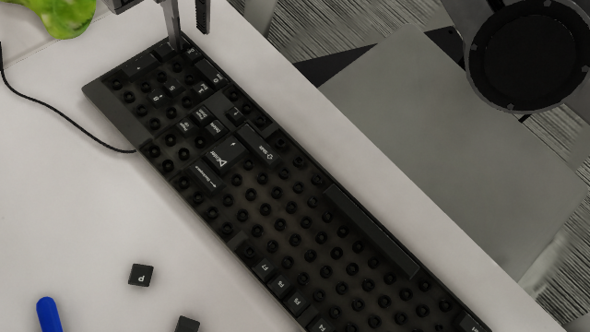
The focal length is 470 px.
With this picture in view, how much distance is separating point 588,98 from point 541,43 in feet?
2.402

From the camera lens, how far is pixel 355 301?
0.423m

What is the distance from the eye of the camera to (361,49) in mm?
1158

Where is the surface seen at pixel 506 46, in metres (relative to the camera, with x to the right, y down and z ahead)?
(0.109, -0.062, 0.244)

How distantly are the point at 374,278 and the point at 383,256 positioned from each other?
24 mm

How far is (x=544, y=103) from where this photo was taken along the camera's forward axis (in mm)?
251

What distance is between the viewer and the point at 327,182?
0.476 metres

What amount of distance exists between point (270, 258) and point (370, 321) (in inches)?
4.10

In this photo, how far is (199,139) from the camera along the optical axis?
47.1 centimetres

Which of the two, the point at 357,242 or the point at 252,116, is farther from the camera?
the point at 252,116

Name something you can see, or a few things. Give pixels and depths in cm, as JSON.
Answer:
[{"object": "blue screwdriver", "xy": [46, 303], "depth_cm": 38.5}, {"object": "black keyboard", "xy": [186, 112], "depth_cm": 47.8}, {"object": "loose black keycap", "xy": [136, 275], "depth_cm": 40.7}]

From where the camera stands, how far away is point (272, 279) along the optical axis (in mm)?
417

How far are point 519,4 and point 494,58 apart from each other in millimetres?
28

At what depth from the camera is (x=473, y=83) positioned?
26.0cm

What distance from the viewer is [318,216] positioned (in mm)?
459

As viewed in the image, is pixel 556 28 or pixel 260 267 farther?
pixel 260 267

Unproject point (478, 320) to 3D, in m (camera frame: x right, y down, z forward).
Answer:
(0.169, 0.142, 0.434)

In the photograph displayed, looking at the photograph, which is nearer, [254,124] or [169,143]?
[169,143]
